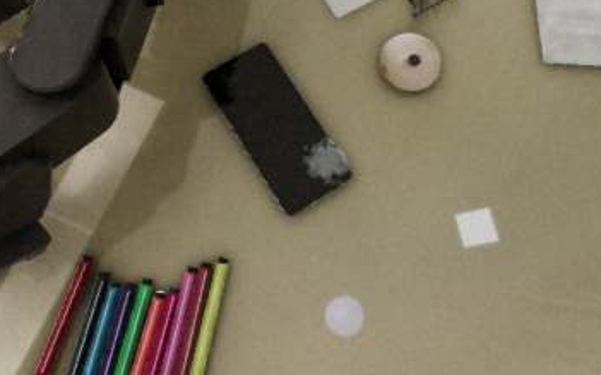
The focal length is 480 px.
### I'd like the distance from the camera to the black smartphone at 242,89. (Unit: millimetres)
Maybe 454 millimetres.

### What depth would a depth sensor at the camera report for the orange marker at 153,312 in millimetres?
About 418 millimetres from the camera.

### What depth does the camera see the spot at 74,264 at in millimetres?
Estimated at 429 millimetres.

